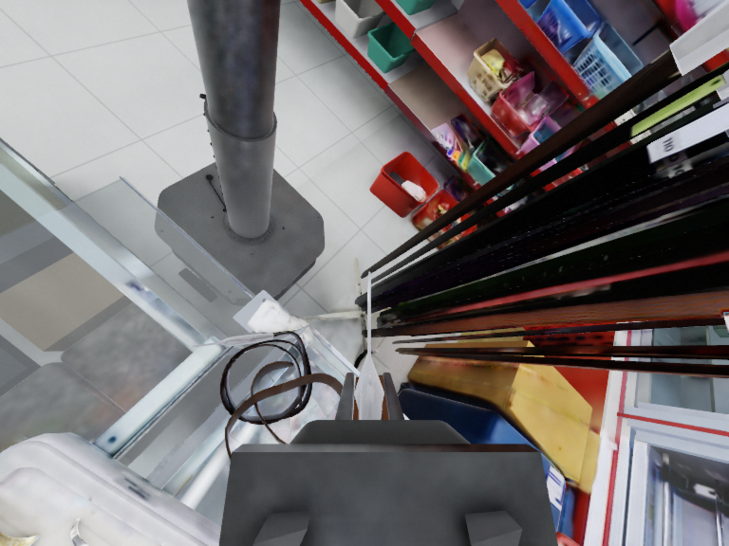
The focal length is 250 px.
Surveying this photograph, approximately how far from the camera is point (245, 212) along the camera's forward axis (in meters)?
0.864

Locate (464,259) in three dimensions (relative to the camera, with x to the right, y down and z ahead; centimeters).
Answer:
(22.4, -3.1, 54.9)

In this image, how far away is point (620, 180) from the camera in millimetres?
284

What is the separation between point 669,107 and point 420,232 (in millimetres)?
533

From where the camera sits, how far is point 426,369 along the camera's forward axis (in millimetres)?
1456

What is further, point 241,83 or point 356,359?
point 356,359

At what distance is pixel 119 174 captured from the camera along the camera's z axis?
127.3 cm

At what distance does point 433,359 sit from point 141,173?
1.925m

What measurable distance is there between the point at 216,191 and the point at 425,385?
141.1 centimetres

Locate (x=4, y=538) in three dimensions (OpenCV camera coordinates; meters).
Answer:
(-0.401, 0.296, 0.274)

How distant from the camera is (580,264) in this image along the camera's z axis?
1.446 feet

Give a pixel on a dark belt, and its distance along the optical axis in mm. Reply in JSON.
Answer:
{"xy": [224, 386], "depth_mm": 418}

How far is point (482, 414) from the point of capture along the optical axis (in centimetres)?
92.7

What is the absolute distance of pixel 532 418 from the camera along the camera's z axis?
3.071 ft

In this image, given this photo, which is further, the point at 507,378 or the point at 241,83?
the point at 507,378

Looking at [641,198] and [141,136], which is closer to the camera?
[641,198]

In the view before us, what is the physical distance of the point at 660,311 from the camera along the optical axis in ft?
1.049

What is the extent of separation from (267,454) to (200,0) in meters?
0.571
